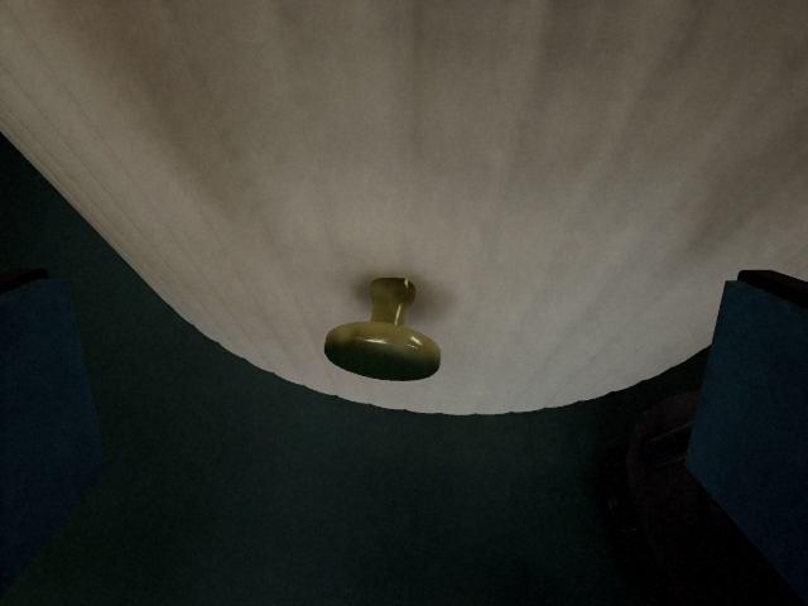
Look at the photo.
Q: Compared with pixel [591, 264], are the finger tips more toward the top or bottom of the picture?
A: The finger tips are nearer the bottom of the picture than pixel [591, 264].
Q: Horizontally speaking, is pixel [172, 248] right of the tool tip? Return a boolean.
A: false
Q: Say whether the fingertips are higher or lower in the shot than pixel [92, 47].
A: The fingertips are lower in the shot.
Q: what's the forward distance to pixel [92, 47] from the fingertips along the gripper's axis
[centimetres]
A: 1.6 centimetres from the fingertips.
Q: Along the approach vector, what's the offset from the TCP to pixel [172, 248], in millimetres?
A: 64 millimetres in the pointing direction.
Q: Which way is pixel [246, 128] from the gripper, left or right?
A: Left, that's it.
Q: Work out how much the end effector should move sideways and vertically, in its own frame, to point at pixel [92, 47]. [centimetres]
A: You'd move 4.2 centimetres left and 4.3 centimetres up.
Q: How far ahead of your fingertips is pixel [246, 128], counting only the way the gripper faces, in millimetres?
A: 17 millimetres.
